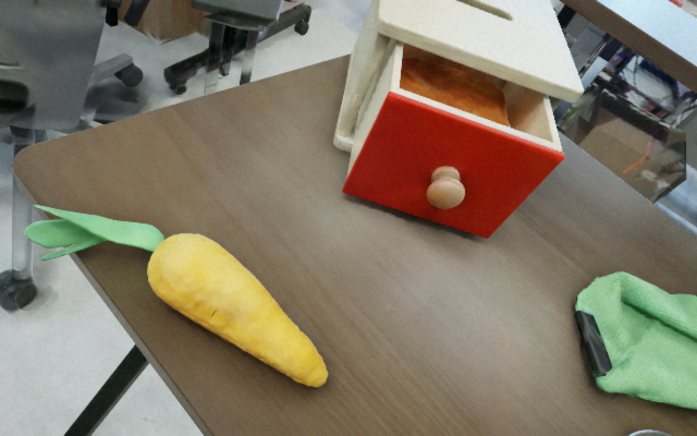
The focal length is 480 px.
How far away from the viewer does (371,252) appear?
0.320 meters

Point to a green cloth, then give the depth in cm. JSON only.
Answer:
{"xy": [650, 331], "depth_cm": 34.2}

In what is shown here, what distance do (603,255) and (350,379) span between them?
26.0 cm

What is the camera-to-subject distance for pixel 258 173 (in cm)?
33.2

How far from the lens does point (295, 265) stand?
0.294 m

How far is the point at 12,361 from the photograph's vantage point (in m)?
0.842

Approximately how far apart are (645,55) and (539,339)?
9.79 inches

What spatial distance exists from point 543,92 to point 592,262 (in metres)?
0.155

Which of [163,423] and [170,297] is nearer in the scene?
[170,297]

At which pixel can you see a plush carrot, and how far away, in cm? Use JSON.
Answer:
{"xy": [209, 293], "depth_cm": 22.9}

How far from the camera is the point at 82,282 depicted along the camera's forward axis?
96.6cm

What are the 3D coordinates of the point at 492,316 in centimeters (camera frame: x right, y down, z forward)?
(9.6, 6.6, 31.8)

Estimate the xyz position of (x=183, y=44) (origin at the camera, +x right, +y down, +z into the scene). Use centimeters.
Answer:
(-53.7, -56.5, 154.9)

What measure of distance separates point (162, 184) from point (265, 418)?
15.7 cm

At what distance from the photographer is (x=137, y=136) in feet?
1.046

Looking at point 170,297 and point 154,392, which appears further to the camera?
point 154,392

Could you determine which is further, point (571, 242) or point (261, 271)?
point (571, 242)

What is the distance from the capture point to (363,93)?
34.0cm

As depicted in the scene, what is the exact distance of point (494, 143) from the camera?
284 millimetres
